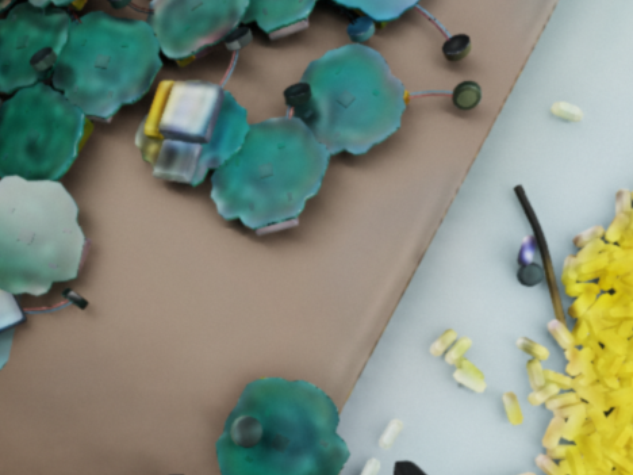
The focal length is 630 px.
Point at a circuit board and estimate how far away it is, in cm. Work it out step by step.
Pixel: (294, 424)
Opposite edges: (229, 415), (340, 471)
Size in the image = sqrt((340 - 229)^2 + (471 - 415)^2) = 124 px
Physical size ≈ 2.5 cm
Distance from the camera = focal length * physical size / size in the image = 630 * 2.5 / 124 = 12.7 cm
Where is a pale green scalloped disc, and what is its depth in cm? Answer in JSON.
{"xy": [38, 232], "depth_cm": 13.8}
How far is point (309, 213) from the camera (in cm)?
14.0
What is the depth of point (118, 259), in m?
0.143
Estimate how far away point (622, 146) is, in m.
0.162
